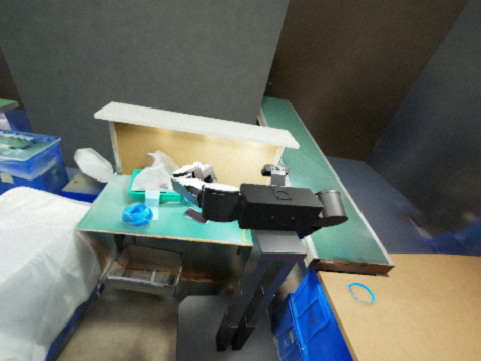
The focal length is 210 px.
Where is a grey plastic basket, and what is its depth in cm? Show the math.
Position in the image: (153, 279)
Endpoints: (113, 264), (178, 275)
Apparent span = √((178 − 113)² + (275 − 264)²) = 66 px
Actual span ≈ 48.1 cm
Distance = focal length × actual span ÷ apparent span = 210 × 48.1 ÷ 66 = 153.0 cm
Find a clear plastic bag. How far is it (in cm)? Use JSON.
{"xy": [152, 173], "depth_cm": 137.9}
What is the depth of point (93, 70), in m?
2.12
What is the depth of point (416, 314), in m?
1.04
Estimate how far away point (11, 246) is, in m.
0.96
